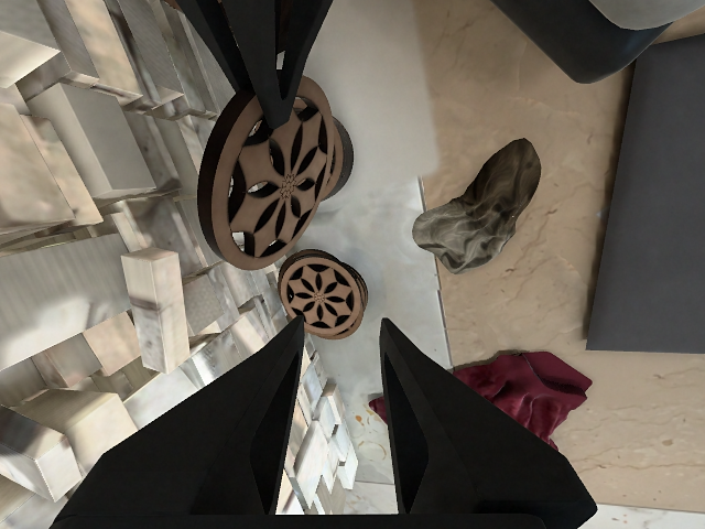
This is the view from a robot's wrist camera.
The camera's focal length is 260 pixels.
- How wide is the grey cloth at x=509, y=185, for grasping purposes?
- 0.102 meters
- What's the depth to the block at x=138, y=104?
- 0.268 meters
